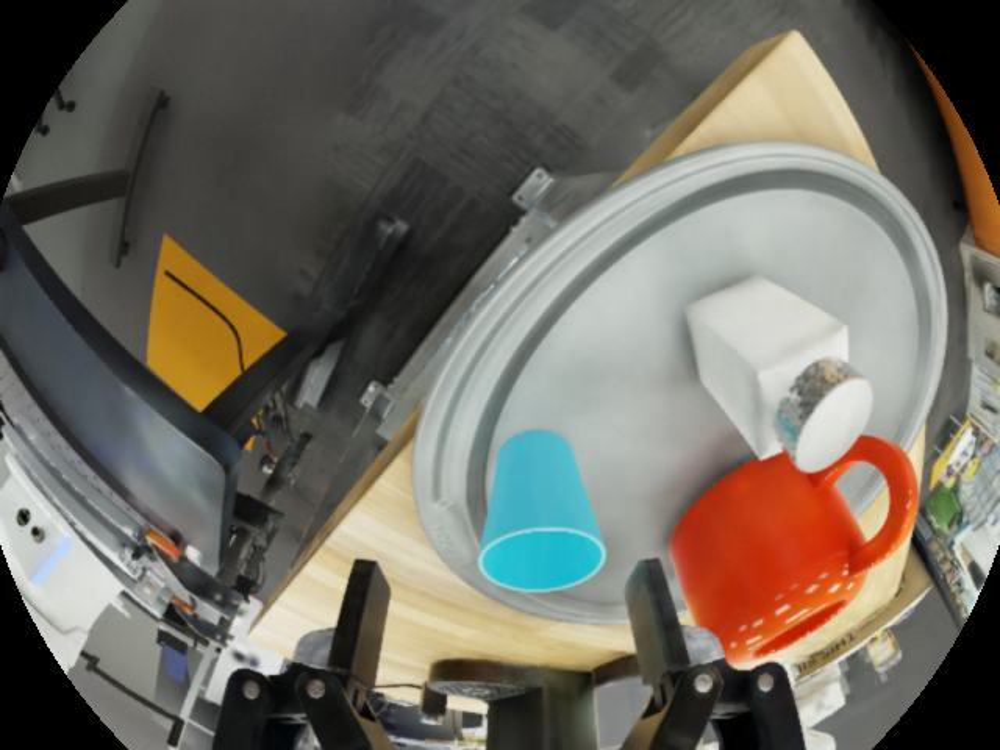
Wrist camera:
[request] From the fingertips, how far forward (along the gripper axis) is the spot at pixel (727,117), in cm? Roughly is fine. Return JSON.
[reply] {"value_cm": 5}
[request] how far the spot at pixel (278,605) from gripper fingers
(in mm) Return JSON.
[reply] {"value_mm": 346}
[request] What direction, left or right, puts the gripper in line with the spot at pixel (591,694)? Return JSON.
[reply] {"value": "right"}
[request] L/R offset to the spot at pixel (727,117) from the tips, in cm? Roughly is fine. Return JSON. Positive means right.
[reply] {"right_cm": 7}
